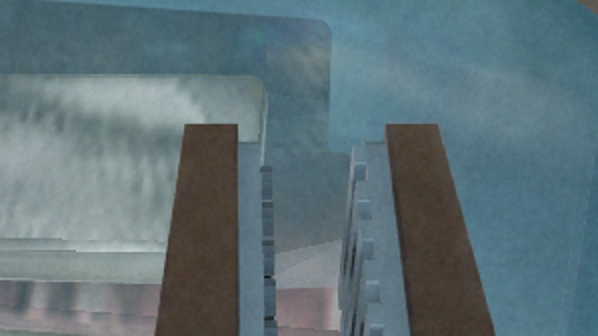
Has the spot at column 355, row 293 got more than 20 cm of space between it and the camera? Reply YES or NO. NO
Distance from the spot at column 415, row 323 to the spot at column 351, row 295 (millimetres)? About 16 mm
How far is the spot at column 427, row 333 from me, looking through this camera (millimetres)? About 98 mm
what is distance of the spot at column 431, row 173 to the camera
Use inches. About 4.3 in
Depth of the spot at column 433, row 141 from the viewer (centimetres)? About 11.2 cm
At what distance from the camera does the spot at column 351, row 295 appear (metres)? About 0.115 m
